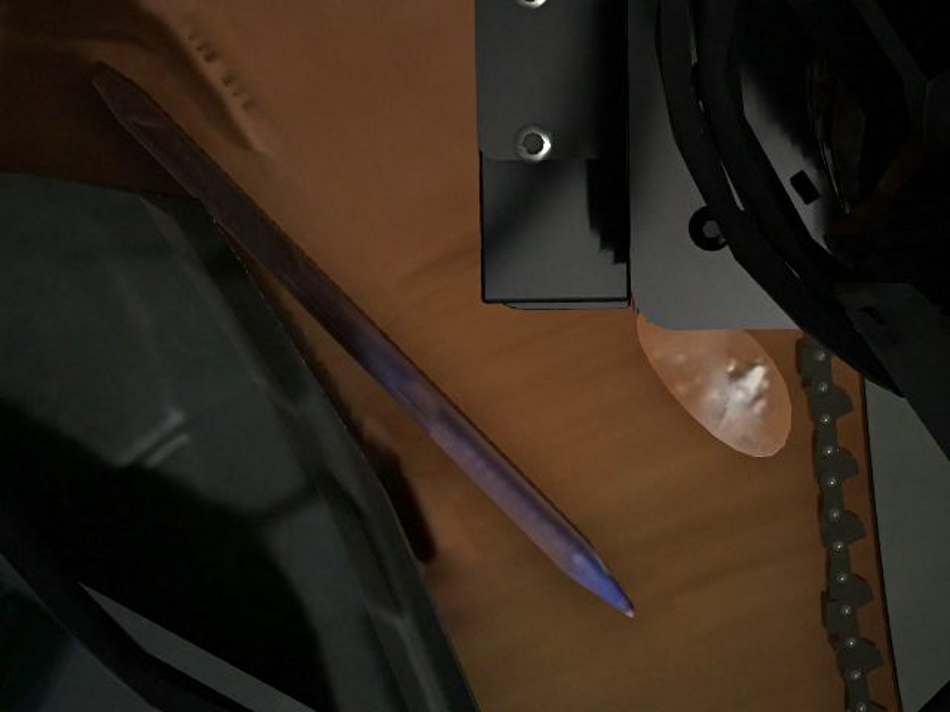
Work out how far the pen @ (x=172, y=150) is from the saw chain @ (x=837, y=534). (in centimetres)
~14.9 centimetres
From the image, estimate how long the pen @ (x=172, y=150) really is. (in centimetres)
~15.2 centimetres
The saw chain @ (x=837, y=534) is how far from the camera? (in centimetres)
~70.0 centimetres
